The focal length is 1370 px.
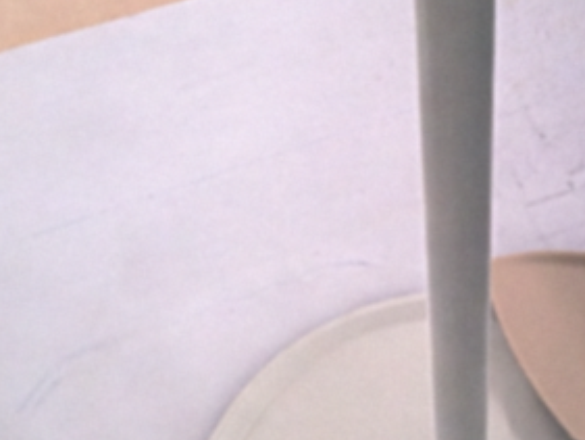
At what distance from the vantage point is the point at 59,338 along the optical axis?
0.599 meters

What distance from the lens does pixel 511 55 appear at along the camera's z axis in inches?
26.46

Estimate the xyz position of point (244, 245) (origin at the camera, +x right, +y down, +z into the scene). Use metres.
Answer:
(-0.021, 0.011, 0.619)

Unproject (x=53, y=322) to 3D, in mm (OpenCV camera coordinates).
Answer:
(-103, 44, 605)

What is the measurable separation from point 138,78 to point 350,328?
196mm

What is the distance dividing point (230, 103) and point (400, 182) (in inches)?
3.92

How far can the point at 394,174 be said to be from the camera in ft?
2.079

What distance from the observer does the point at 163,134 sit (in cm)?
66.7

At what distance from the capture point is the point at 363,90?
2.195 feet

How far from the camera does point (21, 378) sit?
589 millimetres

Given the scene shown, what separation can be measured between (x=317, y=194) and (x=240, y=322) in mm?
75

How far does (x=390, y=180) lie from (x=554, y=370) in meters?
0.147

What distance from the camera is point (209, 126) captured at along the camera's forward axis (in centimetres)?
66.6

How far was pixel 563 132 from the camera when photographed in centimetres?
63.7

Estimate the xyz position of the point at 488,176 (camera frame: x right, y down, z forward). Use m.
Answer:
(0.050, -0.011, 0.350)

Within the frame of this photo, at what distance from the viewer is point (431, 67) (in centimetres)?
31.7
